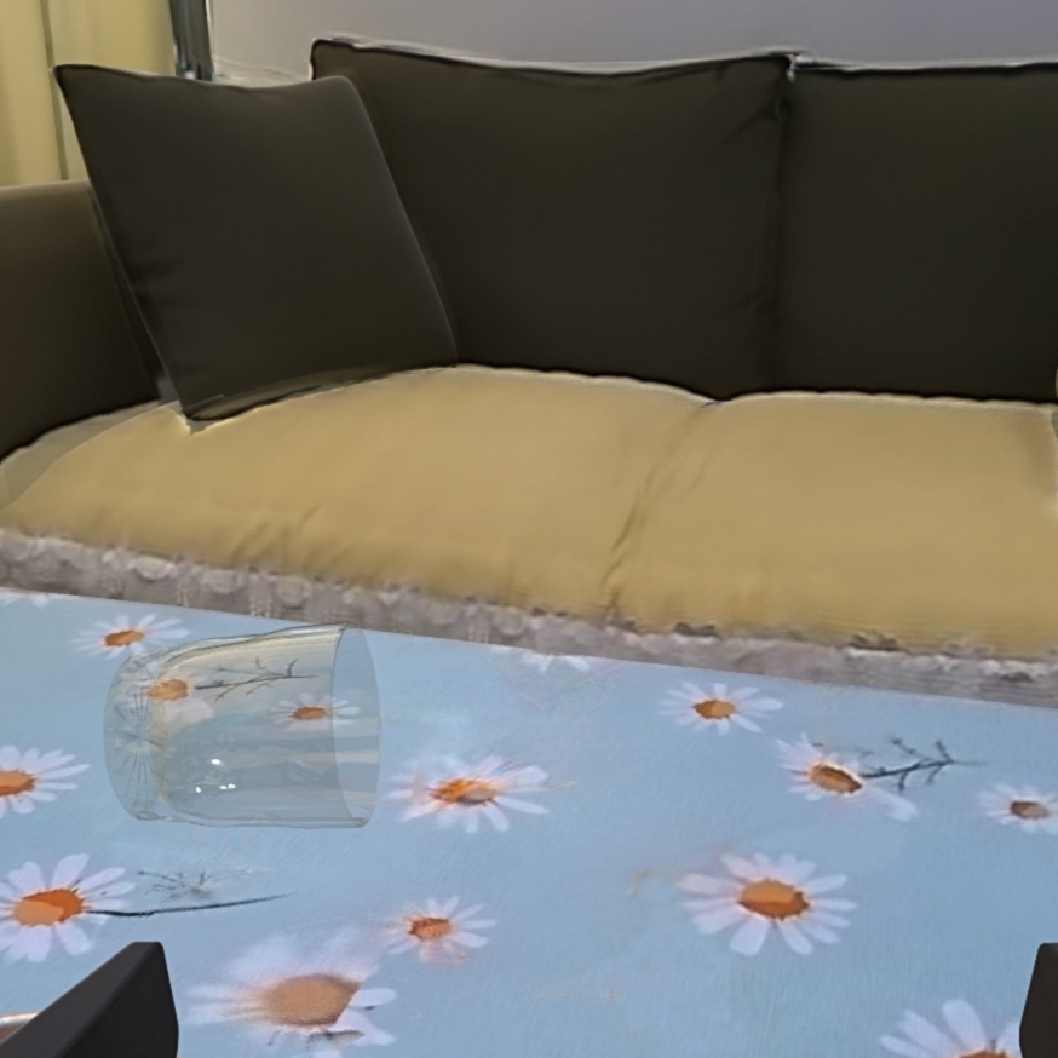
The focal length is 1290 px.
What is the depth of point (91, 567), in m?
1.080
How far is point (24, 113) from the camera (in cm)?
155.0
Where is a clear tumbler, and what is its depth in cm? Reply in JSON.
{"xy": [236, 759], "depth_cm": 46.2}
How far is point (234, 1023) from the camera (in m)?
0.391
